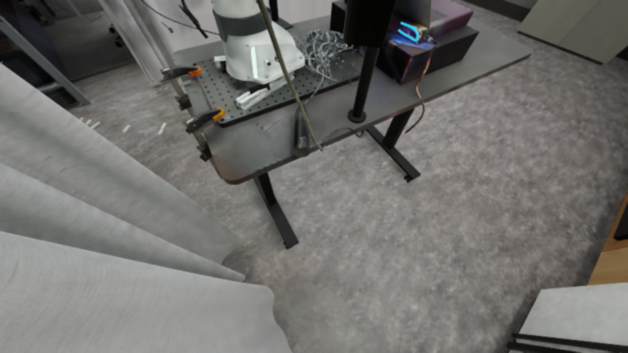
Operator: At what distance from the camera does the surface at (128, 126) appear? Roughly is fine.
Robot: 170 cm
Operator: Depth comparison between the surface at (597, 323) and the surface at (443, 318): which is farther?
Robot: The surface at (443, 318)
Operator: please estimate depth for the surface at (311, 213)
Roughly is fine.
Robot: 135 cm
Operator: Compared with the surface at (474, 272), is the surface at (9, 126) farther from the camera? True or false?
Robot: False
